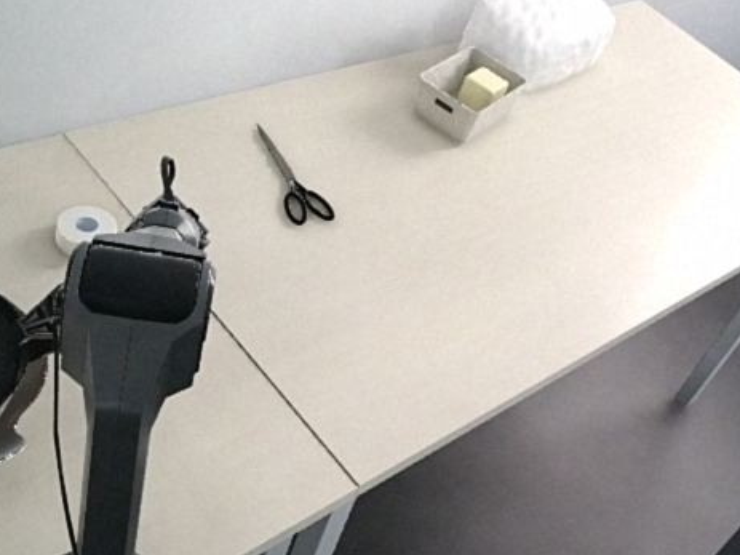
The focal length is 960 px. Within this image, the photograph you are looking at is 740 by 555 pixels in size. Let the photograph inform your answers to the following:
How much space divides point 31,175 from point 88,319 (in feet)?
2.502

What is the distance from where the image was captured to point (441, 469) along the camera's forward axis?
2087 mm

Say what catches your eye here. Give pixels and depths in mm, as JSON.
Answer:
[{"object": "scissors", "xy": [270, 144], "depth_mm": 1496}, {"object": "basket", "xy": [449, 117], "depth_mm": 1613}]

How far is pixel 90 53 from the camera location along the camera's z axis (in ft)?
4.420

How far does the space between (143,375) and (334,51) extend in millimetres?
1121

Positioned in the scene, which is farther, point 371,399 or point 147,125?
point 147,125

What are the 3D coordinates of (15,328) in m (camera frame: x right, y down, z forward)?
(-0.333, 0.048, 0.925)

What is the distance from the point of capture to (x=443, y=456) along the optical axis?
83.16 inches

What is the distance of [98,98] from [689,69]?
126.1cm

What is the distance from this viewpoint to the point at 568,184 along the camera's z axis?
1.629 m

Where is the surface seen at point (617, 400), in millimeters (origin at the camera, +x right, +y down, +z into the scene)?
(616, 306, 2362)

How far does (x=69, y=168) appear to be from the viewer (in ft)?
4.470

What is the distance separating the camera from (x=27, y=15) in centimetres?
124.7

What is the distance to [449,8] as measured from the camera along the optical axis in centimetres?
179.3

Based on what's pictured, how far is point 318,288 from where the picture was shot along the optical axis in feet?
4.299

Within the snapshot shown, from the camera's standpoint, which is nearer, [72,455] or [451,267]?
[72,455]

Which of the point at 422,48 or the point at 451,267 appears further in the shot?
the point at 422,48

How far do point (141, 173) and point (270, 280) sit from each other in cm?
25.8
